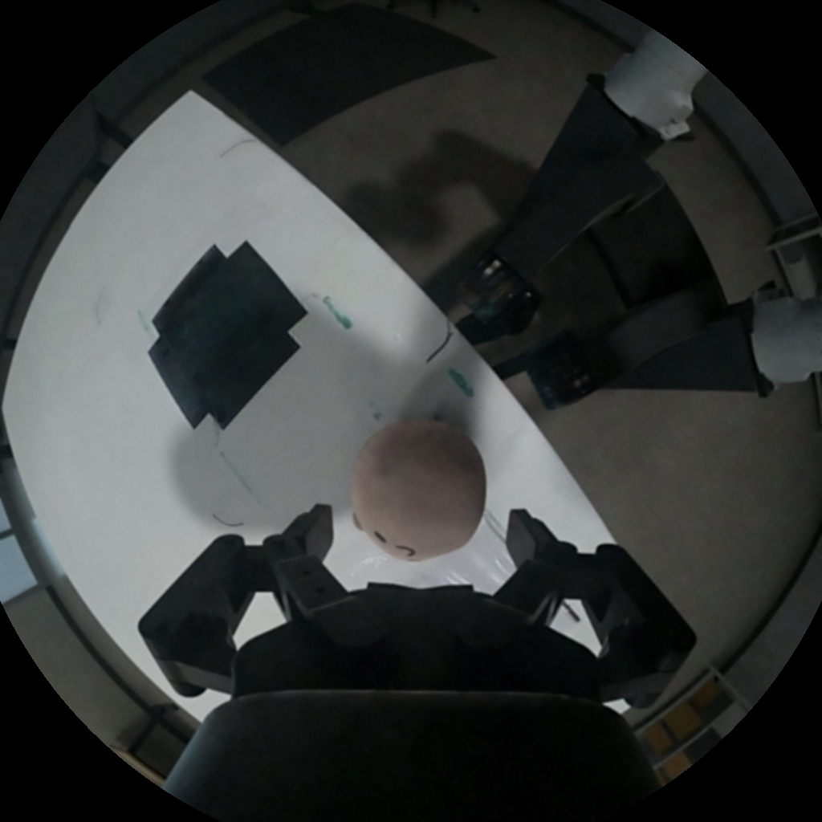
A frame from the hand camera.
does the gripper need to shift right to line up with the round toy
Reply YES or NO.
YES

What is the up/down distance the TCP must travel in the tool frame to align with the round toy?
The end-effector-frame vertical offset from the gripper line to the round toy comes out to 0.016 metres up.

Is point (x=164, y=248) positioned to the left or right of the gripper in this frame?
From the hand's current position, point (x=164, y=248) is to the left.

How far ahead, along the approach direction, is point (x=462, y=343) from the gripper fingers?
In the gripper's forward direction, the gap from the tips to point (x=462, y=343) measures 0.096 metres.

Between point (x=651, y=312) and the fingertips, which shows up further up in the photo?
In the photo, point (x=651, y=312) appears further up.

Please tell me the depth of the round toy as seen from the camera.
From the lens, the round toy is about 0.161 metres away.

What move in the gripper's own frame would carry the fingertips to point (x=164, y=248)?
The fingertips will meet point (x=164, y=248) after a gripper-frame move of 0.273 metres to the left, 0.221 metres up and 0.094 metres forward.

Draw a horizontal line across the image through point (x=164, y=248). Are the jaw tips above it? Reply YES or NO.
NO.

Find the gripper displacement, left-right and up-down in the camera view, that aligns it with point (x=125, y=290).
In the wrist camera view, aligning the jaws with point (x=125, y=290) takes a move of 0.337 metres to the left and 0.185 metres up.

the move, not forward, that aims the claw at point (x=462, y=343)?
For a straight-on approach to point (x=462, y=343), shift the end effector 0.032 metres to the right and 0.098 metres up.

